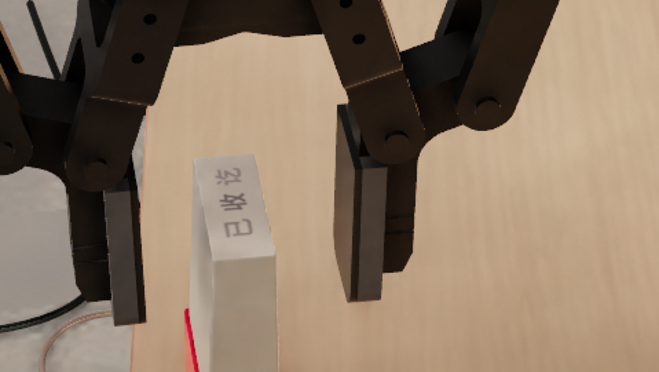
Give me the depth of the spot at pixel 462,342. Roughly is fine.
0.64m
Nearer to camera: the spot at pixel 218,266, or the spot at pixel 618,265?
the spot at pixel 218,266
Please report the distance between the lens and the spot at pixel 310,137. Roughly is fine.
0.70m
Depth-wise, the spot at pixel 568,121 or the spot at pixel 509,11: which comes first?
the spot at pixel 509,11
